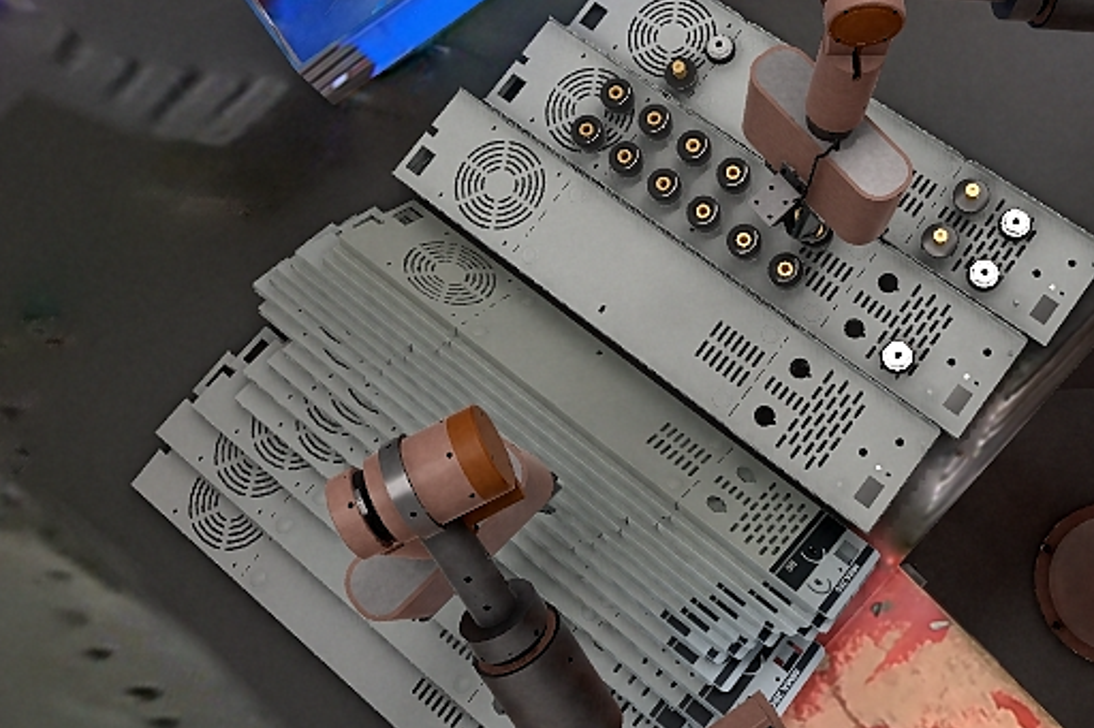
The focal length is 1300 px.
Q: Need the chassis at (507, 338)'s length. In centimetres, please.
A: 54.0 centimeters
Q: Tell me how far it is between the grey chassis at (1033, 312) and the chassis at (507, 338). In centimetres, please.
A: 45.7 centimeters
